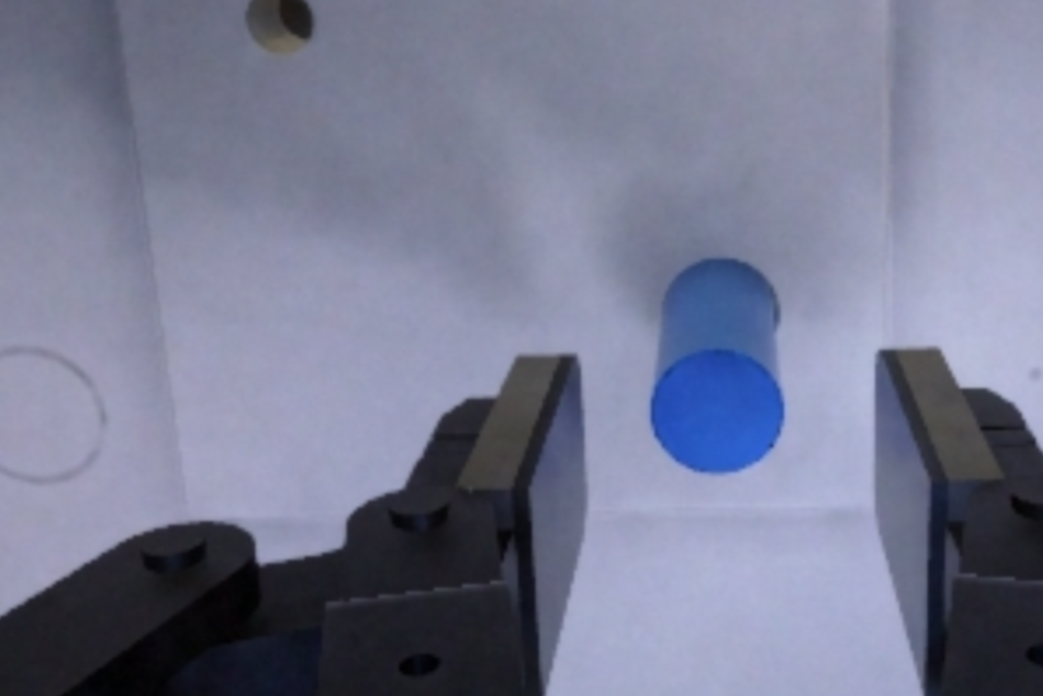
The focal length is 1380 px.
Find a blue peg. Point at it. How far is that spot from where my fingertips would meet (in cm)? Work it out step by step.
Where the fingertips would meet: at (729, 451), depth ~ 15.3 cm
Blue peg: at (726, 309), depth ~ 17.6 cm
Forward = object depth - fingertip depth = 17.6 - 15.3 = 2.3 cm
Right of the fingertips ~ 0.0 cm
Down from the fingertips ~ -1.5 cm
Total distance = sqrt(forward**2 + right**2 + down**2) = sqrt(2.3**2 + 0.0**2 + (-1.5)**2) = 2.7 cm
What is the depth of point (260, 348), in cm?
20.0
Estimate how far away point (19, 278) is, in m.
0.212
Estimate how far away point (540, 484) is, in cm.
12.7
